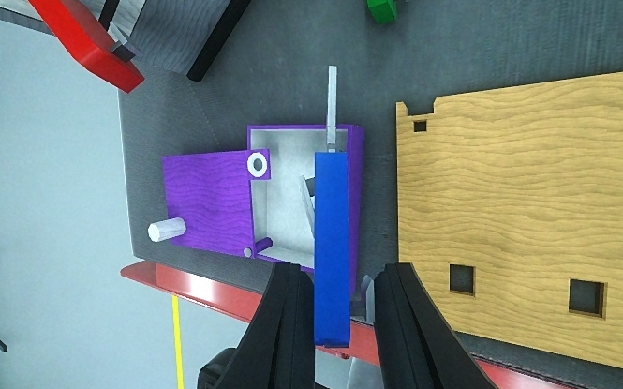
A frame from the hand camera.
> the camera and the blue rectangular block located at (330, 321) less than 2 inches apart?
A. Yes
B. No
B
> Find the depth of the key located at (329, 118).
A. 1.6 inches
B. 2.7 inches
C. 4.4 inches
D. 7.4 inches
C
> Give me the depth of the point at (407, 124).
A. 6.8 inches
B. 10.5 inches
A
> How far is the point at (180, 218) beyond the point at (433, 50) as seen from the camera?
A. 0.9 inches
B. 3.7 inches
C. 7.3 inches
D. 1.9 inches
B
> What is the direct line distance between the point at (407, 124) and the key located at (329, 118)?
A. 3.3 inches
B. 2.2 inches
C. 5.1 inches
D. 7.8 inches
A
